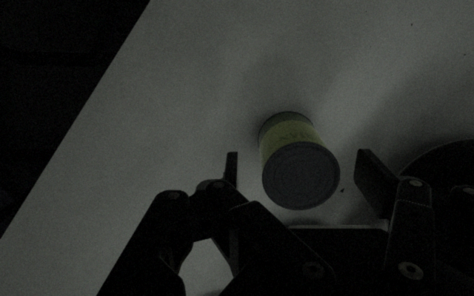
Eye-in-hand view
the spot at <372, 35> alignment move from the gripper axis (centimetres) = right by 5.3, up by 6.8
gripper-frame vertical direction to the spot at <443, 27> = up
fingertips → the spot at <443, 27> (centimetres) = 13.0
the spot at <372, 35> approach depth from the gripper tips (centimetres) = 4.7
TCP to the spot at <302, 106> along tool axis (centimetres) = 4.6
